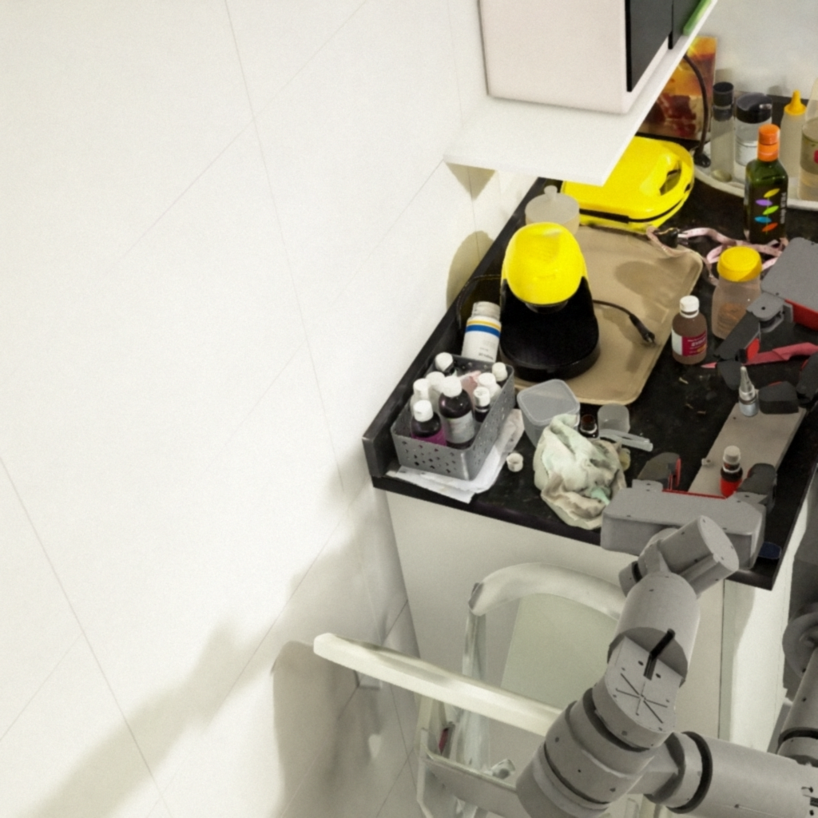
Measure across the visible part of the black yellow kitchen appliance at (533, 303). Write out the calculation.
Actual size ≈ 15.1 cm
Opposite edges: (500, 307), (591, 297)
Apparent size = √((591 − 500)² + (307 − 297)²) = 92 px
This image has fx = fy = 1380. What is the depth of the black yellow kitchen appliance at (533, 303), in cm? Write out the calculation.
Depth = focal length × actual size / apparent size = 1380 × 15.1 / 92 = 226.5 cm
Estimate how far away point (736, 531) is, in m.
1.546
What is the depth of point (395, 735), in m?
2.486
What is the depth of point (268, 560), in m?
1.909
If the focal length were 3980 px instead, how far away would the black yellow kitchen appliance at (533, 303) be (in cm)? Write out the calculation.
Depth = focal length × actual size / apparent size = 3980 × 15.1 / 92 = 653.2 cm
